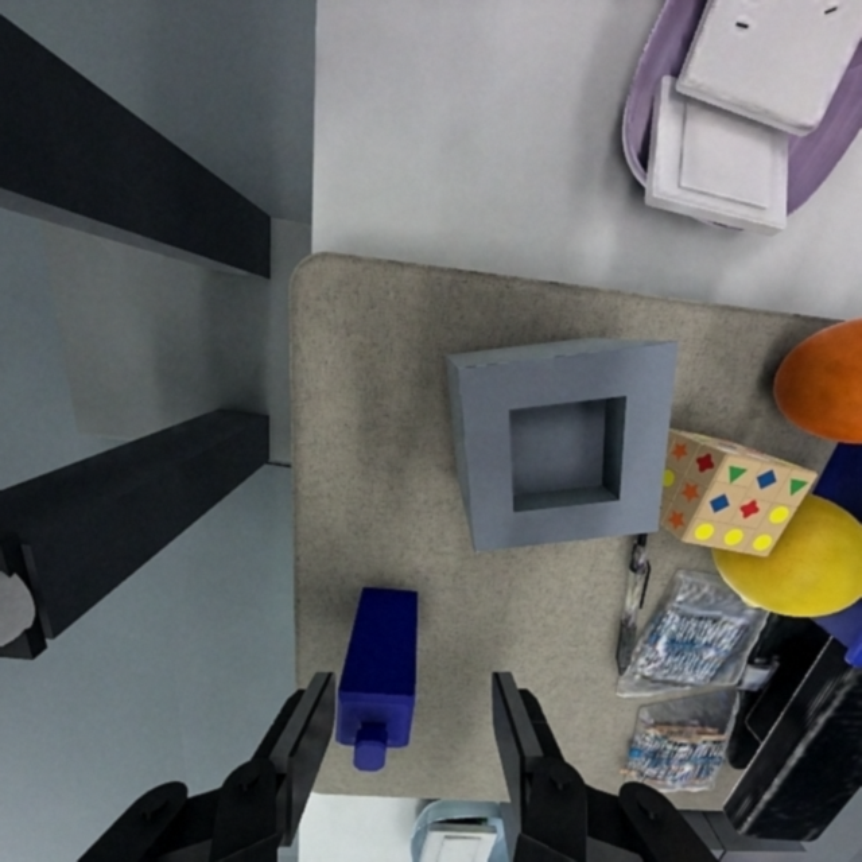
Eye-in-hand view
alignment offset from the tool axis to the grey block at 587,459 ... right: 0.08 m and up: 0.09 m
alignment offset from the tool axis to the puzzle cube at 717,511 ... right: 0.16 m and up: 0.06 m
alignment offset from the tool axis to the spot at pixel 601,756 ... right: 0.18 m and down: 0.21 m
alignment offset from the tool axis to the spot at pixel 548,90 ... right: 0.08 m and up: 0.32 m
